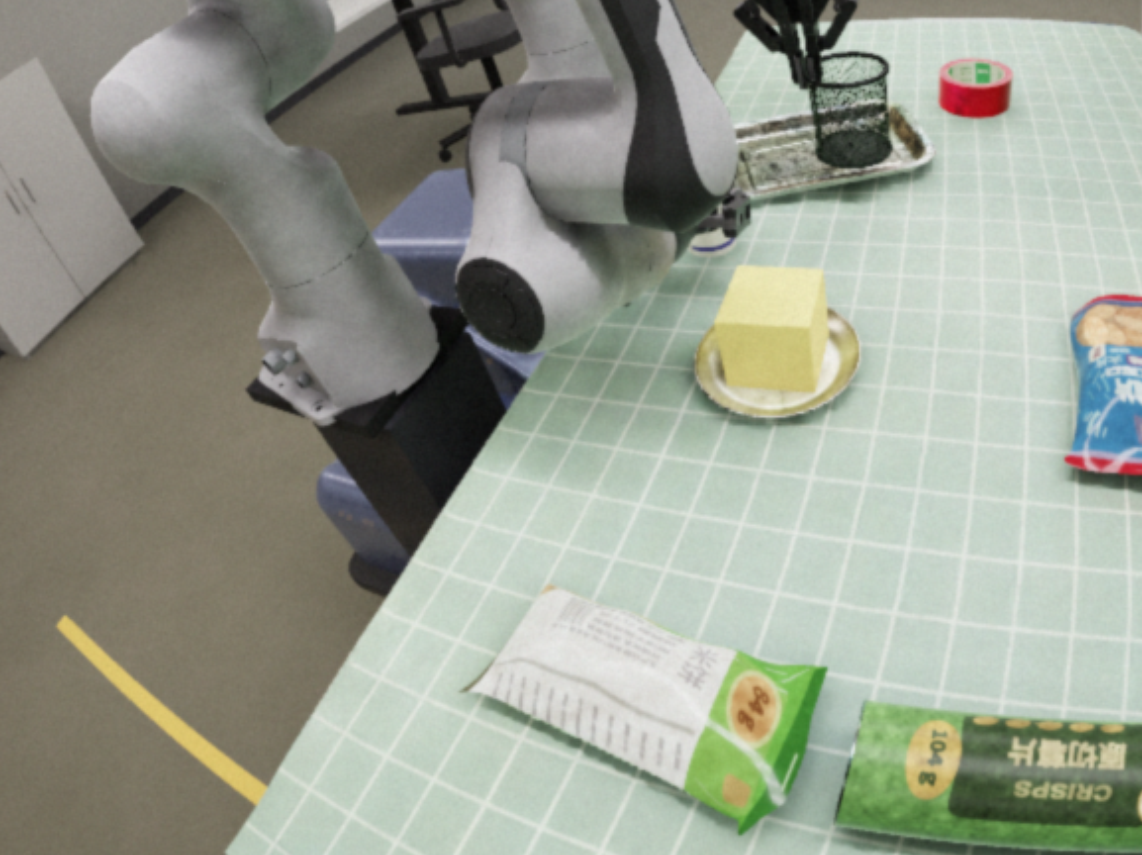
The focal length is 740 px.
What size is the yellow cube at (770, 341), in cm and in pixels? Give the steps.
True span ~ 9.6 cm
Edge pixels: (769, 389), (774, 267)
Span in the image = sqrt((774 - 769)**2 + (389 - 267)**2) = 122 px
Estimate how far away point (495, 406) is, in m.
0.81
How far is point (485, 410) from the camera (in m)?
0.79
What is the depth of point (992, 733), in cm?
26.0
